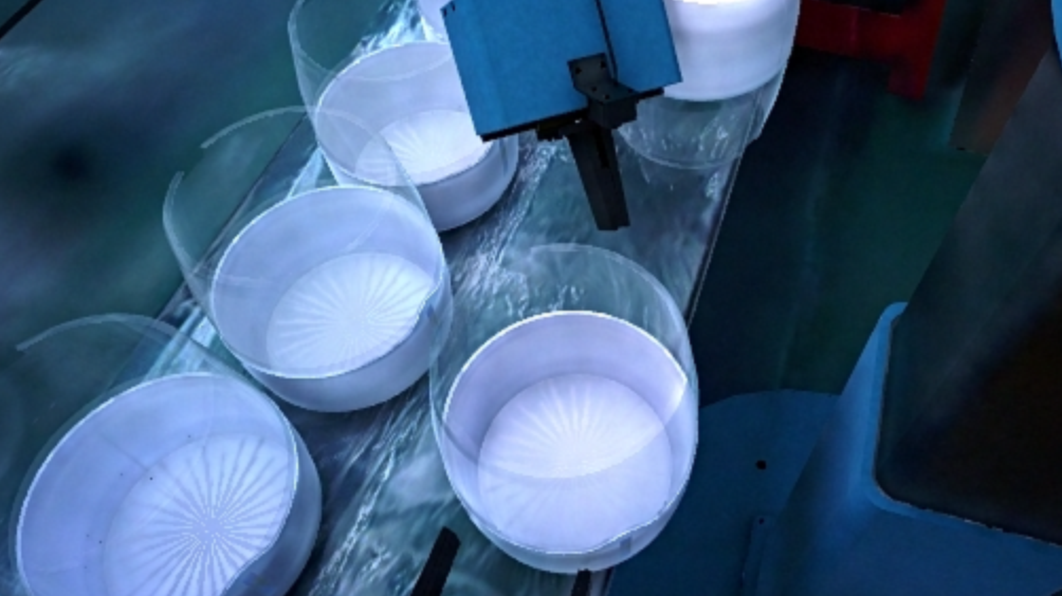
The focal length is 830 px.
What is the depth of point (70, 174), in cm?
75.9
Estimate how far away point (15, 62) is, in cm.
84.3
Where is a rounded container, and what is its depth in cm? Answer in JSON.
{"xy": [309, 193], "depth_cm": 61.8}
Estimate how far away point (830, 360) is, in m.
1.457
